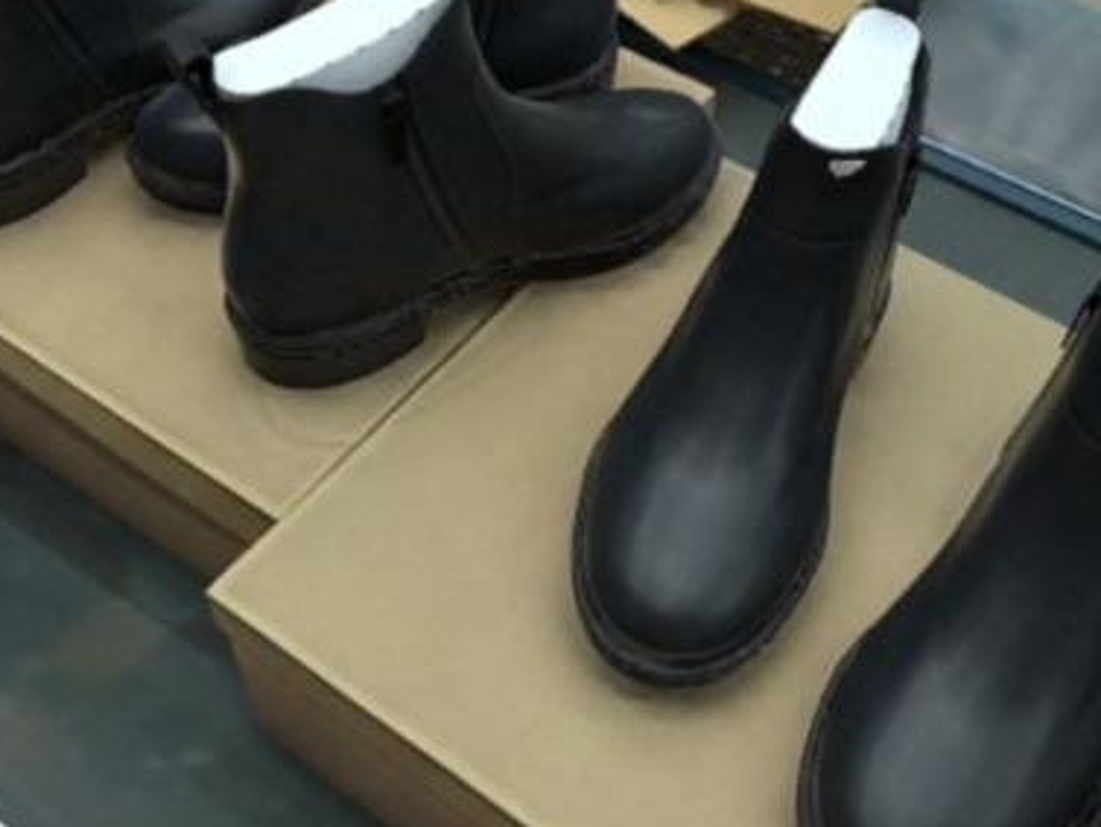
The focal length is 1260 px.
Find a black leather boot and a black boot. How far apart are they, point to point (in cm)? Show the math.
Black leather boot: at (331, 241), depth ≈ 49.5 cm
Black boot: at (693, 518), depth ≈ 45.4 cm
Offset across the image ≈ 17.4 cm
Depth offset = 49.5 - 45.4 = 4.1 cm
Distance = √(offset across the image² + depth offset²) = √(17.4² + 4.1²) = 17.9 cm
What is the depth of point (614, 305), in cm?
58.6
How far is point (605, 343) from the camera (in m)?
0.571
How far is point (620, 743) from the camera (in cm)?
45.1
